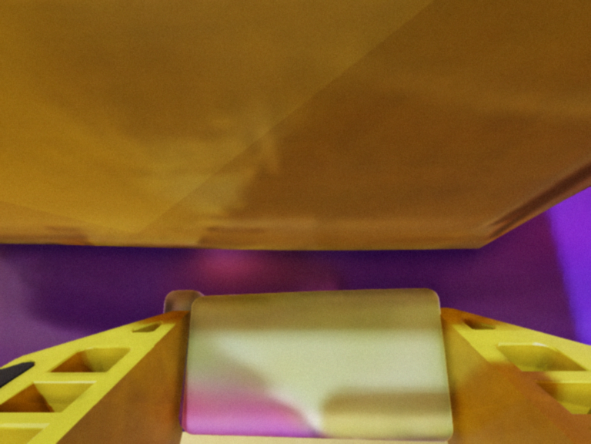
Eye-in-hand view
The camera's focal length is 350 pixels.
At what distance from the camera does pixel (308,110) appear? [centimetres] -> 6.8
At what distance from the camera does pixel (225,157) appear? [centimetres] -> 8.6
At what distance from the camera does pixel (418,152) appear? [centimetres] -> 8.2
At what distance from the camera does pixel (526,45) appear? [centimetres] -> 5.2
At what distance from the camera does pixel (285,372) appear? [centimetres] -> 8.2
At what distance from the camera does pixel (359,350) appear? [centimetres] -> 8.2
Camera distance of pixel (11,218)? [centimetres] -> 13.8
